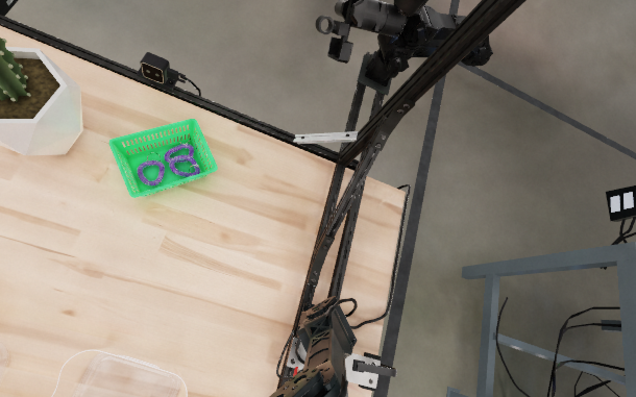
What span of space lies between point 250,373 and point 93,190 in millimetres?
440

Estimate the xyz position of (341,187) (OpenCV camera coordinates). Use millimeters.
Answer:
(55, -27, 781)

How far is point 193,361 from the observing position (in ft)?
1.924

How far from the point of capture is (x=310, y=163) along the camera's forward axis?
0.773m

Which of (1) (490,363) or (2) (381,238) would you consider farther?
(1) (490,363)

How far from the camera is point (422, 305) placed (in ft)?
5.627

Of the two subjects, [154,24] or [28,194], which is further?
[154,24]

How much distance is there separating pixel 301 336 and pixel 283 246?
0.752 ft

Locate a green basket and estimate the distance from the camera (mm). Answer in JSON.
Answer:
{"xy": [128, 159], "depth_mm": 646}

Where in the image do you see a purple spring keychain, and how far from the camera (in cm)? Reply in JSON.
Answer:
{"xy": [161, 165], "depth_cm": 65.1}

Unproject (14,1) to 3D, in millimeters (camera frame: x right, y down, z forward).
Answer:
(-727, -472, 802)

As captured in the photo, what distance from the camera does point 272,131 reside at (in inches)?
30.09

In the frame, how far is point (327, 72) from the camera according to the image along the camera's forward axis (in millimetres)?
1952

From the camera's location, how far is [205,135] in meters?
0.711

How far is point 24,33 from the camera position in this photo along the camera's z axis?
65.3 cm

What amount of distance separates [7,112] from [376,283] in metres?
0.708

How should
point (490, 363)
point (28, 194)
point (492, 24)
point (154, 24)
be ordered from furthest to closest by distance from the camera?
point (154, 24) > point (490, 363) > point (28, 194) > point (492, 24)

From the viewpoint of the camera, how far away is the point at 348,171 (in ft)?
2.623

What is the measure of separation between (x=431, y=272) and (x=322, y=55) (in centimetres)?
137.3
